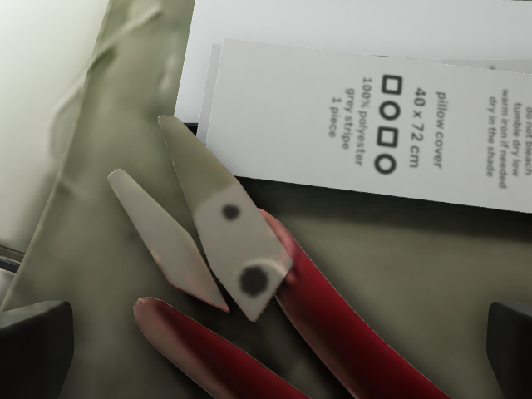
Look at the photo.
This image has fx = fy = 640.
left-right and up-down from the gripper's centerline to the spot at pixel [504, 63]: 0.048 m to the right / 0.048 m up
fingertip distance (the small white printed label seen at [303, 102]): 0.046 m
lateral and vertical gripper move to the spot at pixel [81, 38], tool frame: 0.044 m to the left / 0.054 m up
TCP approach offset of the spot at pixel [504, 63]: 0.028 m
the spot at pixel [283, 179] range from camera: 0.125 m
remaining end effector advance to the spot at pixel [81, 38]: 0.038 m
